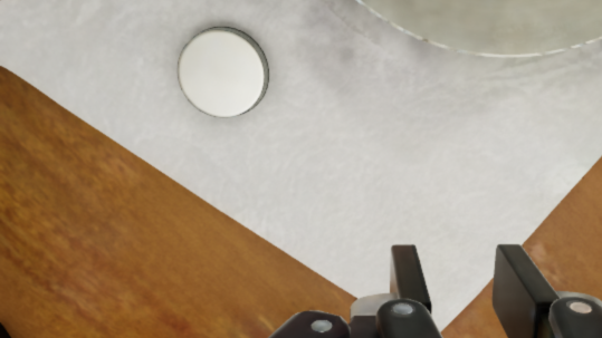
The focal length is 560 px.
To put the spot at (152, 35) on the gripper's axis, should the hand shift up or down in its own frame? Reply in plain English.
For pointing at the spot at (152, 35), the required vertical shift in the gripper frame is up.
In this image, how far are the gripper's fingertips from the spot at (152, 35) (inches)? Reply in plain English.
The distance separating the spot at (152, 35) from the fingertips is 7.6 inches.
